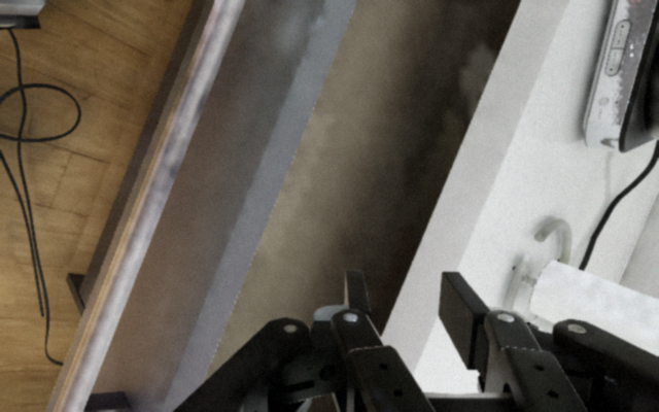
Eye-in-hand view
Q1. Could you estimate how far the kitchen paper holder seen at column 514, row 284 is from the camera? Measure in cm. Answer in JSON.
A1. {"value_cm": 34.9}

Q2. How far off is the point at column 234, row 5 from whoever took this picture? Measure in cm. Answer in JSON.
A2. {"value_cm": 19.6}

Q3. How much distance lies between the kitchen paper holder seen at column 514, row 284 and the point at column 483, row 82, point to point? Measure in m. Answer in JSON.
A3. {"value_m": 0.300}

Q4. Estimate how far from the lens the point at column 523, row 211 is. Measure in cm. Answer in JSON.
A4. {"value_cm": 33.6}

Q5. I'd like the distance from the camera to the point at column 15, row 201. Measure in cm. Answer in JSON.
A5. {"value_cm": 84.9}

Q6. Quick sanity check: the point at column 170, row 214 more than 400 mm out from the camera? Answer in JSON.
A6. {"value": false}

